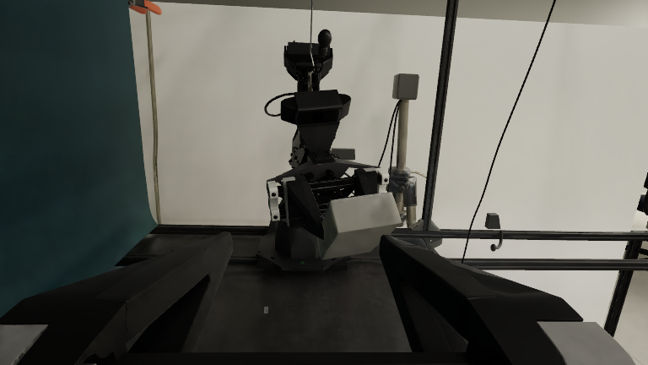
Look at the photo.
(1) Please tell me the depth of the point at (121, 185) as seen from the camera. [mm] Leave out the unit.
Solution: 733
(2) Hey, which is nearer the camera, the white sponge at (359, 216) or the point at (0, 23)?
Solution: white sponge at (359, 216)
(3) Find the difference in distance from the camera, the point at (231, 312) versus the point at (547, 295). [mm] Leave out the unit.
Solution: 484
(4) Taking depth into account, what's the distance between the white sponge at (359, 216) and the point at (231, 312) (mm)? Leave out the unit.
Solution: 389
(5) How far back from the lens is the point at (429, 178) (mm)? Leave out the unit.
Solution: 871
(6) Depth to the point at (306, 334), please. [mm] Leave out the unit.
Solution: 523
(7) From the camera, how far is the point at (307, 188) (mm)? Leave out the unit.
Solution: 375
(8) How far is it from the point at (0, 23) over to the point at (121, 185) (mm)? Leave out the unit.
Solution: 364
